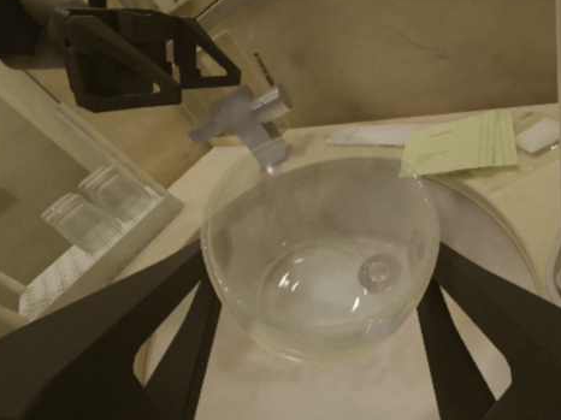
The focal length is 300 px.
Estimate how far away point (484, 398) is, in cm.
8.6
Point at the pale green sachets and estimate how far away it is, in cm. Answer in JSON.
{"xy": [508, 152], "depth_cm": 25.5}
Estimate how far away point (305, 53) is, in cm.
41.6
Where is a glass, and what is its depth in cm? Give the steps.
Location: (72, 223)
Edges: (61, 204), (108, 243)
Size in pixels = sqrt((108 - 61)^2 + (243 - 204)^2) = 61 px
Actual size: about 9.6 cm
Depth = focal length * actual size / size in pixels = 300 * 9.6 / 61 = 47.2 cm
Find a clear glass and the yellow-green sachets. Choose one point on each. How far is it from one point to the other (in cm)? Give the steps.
Clear glass: at (288, 247), depth: about 14.7 cm
Yellow-green sachets: at (478, 132), depth: about 27.7 cm
Gap across the image: about 18.6 cm
Depth gap = 27.7 - 14.7 = 13.0 cm
Distance = sqrt(gap across the image^2 + depth gap^2) = sqrt(18.6^2 + 13.0^2) = 22.7 cm
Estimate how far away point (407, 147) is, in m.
0.33
